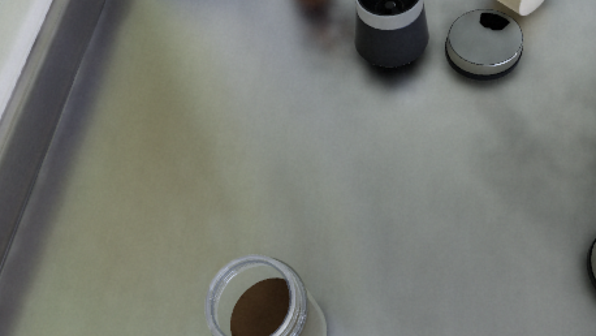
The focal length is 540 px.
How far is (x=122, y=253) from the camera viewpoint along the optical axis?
39.2 cm

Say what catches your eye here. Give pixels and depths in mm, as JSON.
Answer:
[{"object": "silver lid", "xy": [500, 44], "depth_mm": 390}, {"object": "black grinder cap", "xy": [383, 9], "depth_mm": 403}]

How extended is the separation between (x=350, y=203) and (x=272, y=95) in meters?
0.114

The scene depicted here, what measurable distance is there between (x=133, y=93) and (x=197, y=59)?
0.060 metres

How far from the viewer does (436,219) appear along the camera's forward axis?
1.179ft

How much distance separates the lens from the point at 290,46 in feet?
1.474

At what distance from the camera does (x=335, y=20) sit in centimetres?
45.3

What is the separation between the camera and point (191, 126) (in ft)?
1.413

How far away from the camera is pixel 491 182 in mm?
364

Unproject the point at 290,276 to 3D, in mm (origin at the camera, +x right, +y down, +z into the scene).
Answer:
(-3, 53, 265)

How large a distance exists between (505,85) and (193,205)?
0.250m

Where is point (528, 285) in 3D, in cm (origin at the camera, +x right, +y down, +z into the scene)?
(14.4, 7.3, 33.0)

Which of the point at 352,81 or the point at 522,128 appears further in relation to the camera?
the point at 352,81

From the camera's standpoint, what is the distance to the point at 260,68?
44.4 centimetres

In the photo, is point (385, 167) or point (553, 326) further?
point (385, 167)

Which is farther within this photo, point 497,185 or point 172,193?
point 172,193

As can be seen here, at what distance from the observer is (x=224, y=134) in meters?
0.422

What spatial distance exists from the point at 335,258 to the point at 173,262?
11.3cm
